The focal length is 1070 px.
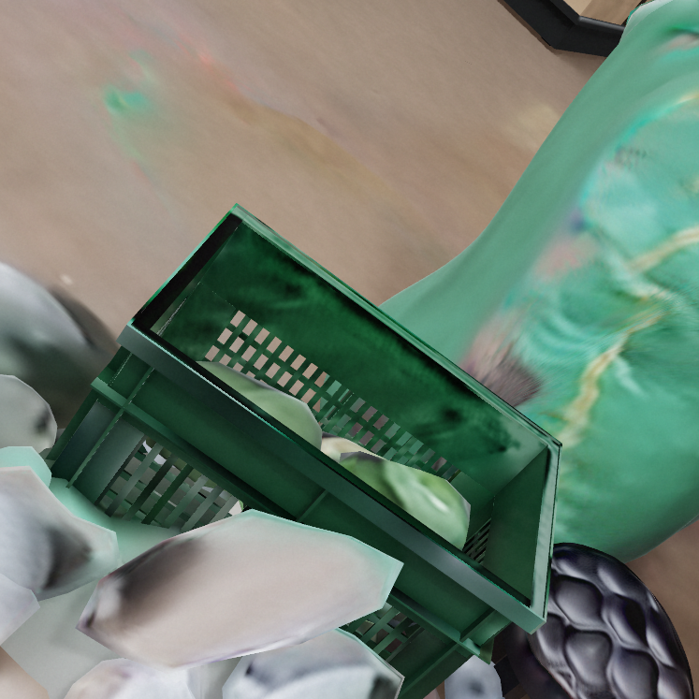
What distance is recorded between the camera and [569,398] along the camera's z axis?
1.473m

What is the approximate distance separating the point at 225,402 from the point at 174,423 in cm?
8.0

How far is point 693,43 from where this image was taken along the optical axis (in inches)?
58.09

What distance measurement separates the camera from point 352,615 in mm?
1126

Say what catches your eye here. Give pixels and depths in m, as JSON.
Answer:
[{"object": "green plastic crate", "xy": [468, 428], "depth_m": 1.430}]

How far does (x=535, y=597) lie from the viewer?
1.156 m

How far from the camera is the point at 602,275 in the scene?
1433 millimetres

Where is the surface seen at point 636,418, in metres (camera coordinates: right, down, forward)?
(0.402, 0.097, 1.487)

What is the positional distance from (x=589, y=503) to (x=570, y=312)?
0.280 m

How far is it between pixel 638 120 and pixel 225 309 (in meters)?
0.603

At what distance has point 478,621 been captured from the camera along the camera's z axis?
3.811 ft

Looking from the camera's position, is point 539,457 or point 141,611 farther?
point 539,457

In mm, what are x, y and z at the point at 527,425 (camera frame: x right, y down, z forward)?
(237, 101, 1417)

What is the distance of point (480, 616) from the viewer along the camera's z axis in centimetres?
116.7

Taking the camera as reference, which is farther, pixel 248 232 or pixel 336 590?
pixel 248 232

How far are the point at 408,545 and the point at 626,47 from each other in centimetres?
84.4

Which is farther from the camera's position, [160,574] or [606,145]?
[606,145]

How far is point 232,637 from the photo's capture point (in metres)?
1.090
